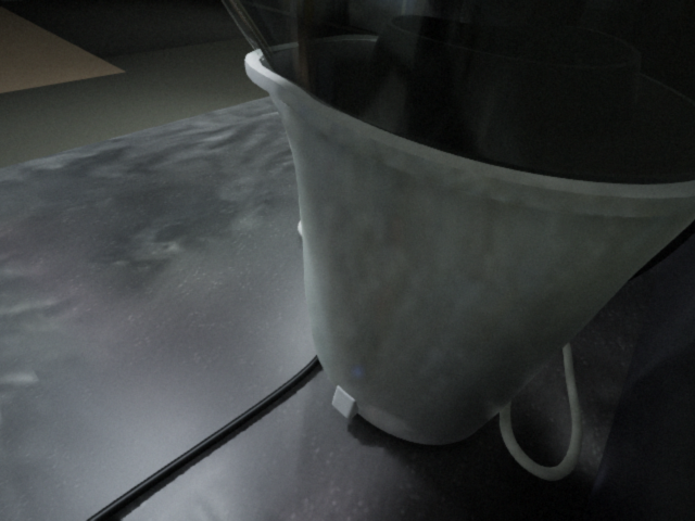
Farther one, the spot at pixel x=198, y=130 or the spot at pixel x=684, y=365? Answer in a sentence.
The spot at pixel x=198, y=130 is farther.
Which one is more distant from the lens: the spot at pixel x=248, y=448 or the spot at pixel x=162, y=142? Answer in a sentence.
I'd go with the spot at pixel x=162, y=142.
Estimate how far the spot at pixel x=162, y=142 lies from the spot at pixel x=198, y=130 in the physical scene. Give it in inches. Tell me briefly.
2 inches
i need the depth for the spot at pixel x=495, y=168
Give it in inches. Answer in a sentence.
It's 3 inches away.
